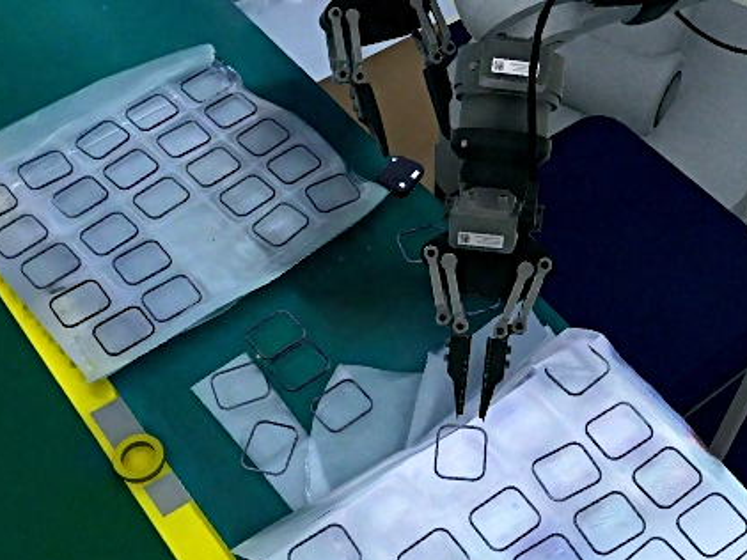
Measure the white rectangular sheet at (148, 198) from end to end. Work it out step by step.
Real size ~ 30.1 cm
Edges: (5, 281), (296, 114)
Size in the image = sqrt((296 - 5)**2 + (281 - 114)**2) = 336 px
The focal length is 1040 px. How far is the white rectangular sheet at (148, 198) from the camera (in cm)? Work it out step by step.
Depth = focal length * real size / size in the image = 1040 * 30.1 / 336 = 93.2 cm
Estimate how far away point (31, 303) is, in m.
0.856
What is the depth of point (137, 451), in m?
0.798
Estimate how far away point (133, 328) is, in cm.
84.4
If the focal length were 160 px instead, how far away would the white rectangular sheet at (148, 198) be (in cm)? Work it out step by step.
Depth = focal length * real size / size in the image = 160 * 30.1 / 336 = 14.3 cm
